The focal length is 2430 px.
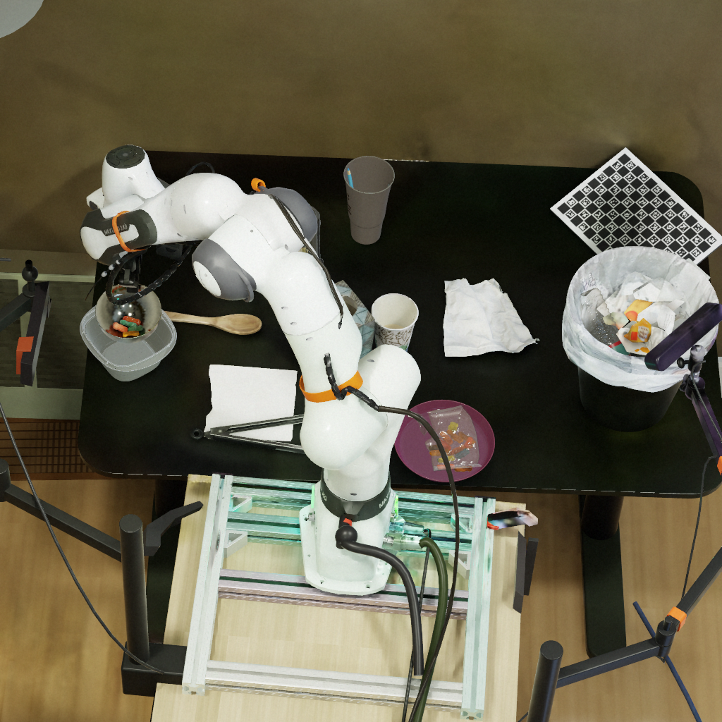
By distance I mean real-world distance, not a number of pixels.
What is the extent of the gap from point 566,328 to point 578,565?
986mm

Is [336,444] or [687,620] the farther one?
[687,620]

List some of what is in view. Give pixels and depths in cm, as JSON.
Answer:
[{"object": "tall grey cup", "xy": [370, 190], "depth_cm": 476.7}, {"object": "small shiny bowl", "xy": [113, 313], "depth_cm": 451.5}, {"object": "crumpled white napkin", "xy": [488, 319], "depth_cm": 467.6}, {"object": "brown wooden spoon", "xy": [223, 323], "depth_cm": 464.4}]

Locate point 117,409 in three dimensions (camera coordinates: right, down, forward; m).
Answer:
(-0.454, 0.090, 4.521)

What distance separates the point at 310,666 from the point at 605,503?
1171mm

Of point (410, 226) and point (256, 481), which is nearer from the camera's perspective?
point (256, 481)

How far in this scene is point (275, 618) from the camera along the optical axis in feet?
13.758

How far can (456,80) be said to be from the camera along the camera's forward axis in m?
4.753

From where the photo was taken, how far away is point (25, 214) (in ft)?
16.732

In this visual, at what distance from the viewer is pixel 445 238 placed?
4.812 meters

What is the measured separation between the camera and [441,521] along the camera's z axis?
14.181ft

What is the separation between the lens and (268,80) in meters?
4.766

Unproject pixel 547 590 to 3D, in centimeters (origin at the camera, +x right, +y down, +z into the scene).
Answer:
(39.8, 49.0, 517.9)

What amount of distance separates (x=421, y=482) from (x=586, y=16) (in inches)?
37.30

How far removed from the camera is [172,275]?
4726 mm

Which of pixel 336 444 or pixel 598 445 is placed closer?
pixel 336 444

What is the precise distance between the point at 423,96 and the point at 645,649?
1398 mm

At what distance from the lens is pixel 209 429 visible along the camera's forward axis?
4.500 meters
